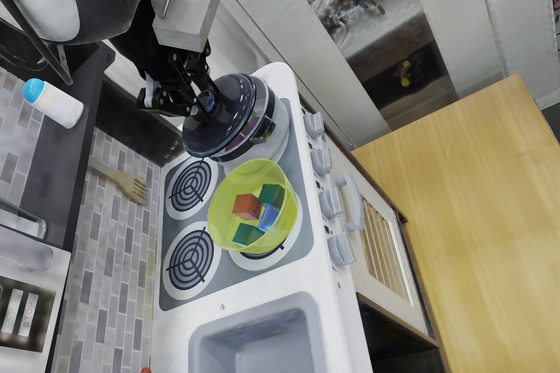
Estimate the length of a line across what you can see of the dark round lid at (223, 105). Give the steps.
Real size ≈ 12.2 cm
Edges: (191, 155), (245, 73)
Apparent size = sqrt((245 - 191)^2 + (155 - 73)^2) = 98 px
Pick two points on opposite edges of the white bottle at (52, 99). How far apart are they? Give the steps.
Real size ≈ 3.2 cm
Edges: (44, 114), (59, 89)
Apparent size = sqrt((59 - 44)^2 + (114 - 89)^2) = 29 px
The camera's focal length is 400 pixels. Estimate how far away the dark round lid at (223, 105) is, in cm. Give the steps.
Depth = focal length * real size / apparent size = 400 * 12.2 / 98 = 49.8 cm
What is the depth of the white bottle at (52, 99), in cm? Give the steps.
Depth = focal length * real size / apparent size = 400 * 3.2 / 29 = 44.1 cm
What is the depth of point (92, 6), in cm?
18.8
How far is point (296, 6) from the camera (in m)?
0.876
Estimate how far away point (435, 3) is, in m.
0.887
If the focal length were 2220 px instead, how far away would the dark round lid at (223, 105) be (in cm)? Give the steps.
Depth = focal length * real size / apparent size = 2220 * 12.2 / 98 = 276.4 cm
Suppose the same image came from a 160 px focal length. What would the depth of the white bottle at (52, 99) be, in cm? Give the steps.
Depth = focal length * real size / apparent size = 160 * 3.2 / 29 = 17.7 cm
